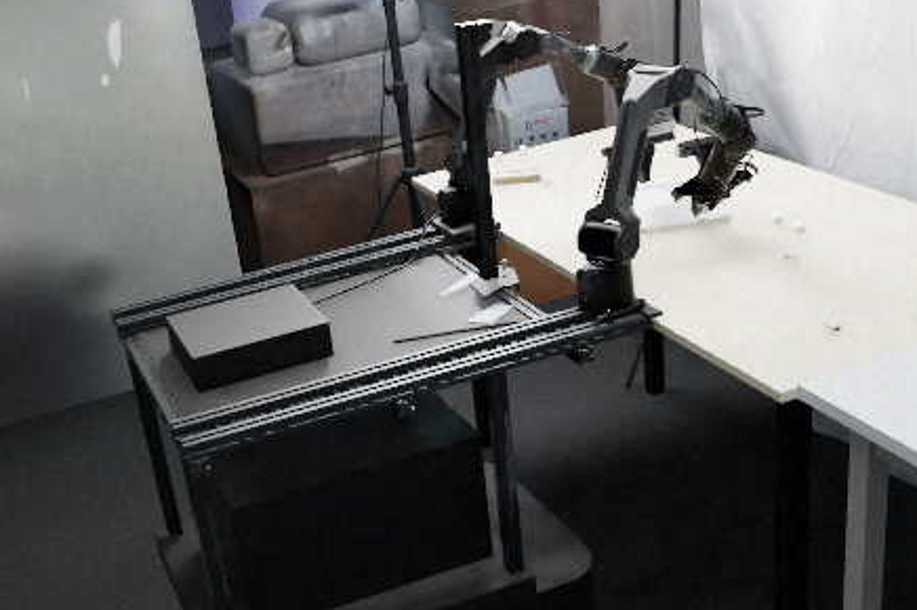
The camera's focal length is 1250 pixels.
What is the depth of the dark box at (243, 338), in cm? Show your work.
Real span ≈ 28.1 cm
Opposite edges: (176, 356), (323, 317)
Apparent span = √((323 - 176)² + (356 - 317)²) = 152 px
Distance = focal length · real span / apparent span = 1250 · 28.1 / 152 = 231.1 cm
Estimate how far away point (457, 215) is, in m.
2.677
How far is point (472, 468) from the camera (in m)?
2.380
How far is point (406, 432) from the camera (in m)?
2.407
